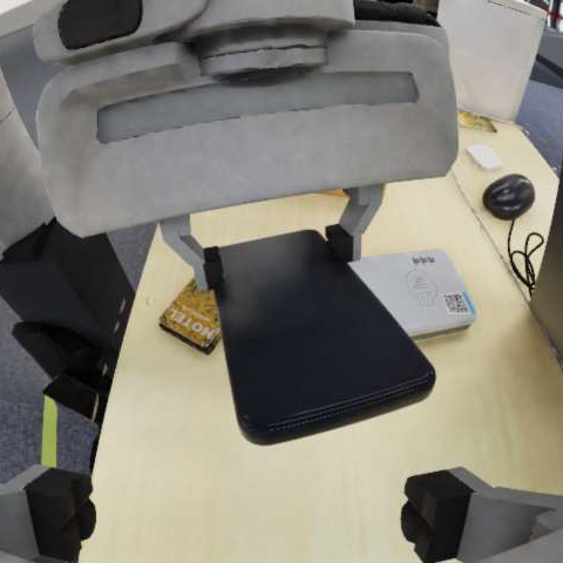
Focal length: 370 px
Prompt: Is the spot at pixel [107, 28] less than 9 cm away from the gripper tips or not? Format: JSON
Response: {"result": false}

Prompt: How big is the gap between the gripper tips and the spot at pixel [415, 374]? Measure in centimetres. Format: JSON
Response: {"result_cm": 7.2}

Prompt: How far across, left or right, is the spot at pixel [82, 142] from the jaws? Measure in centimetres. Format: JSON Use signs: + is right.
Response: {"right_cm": -6.7}

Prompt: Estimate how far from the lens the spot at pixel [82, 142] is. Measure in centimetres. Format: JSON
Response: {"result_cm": 13.2}

